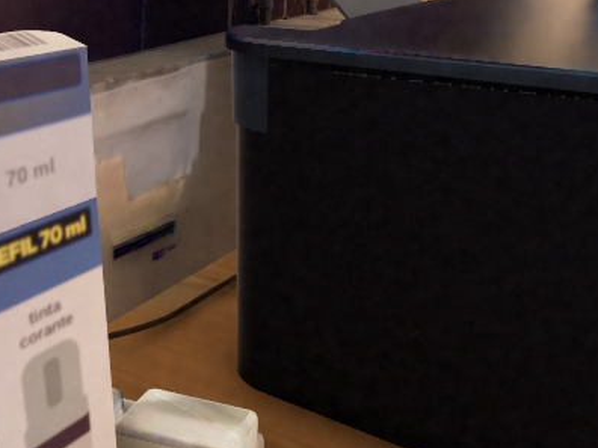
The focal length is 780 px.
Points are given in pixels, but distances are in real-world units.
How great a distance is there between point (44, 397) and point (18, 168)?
0.239 ft

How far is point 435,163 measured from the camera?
0.316 m

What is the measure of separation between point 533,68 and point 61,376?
19.0cm

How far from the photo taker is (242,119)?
0.362m

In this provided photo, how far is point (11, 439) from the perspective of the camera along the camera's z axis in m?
0.216

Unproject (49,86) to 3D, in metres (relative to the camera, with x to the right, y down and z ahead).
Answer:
(-0.063, -0.035, 0.192)

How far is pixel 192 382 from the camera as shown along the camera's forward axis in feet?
1.348

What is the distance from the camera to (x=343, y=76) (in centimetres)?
32.5

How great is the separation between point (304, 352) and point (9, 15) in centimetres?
23.5

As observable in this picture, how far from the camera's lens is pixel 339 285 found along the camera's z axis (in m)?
0.358

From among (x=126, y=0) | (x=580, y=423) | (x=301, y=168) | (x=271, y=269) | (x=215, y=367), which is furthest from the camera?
(x=126, y=0)

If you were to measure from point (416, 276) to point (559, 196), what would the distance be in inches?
2.69

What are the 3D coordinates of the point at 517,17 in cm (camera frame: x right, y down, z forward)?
(10.7, -10.2, 40.7)

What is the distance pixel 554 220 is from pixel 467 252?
0.036 metres

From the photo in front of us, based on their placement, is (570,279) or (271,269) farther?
(271,269)

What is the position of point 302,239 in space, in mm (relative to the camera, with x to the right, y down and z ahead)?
(1, 7, 361)

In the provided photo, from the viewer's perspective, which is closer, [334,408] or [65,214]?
[65,214]

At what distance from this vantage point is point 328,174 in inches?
13.51

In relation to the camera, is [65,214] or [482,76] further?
[482,76]

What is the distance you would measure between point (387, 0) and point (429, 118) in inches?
8.39

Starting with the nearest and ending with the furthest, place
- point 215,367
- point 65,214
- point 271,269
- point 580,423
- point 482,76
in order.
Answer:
point 65,214 < point 482,76 < point 580,423 < point 271,269 < point 215,367

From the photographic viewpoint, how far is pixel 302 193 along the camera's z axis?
353mm

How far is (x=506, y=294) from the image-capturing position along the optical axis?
1.043ft
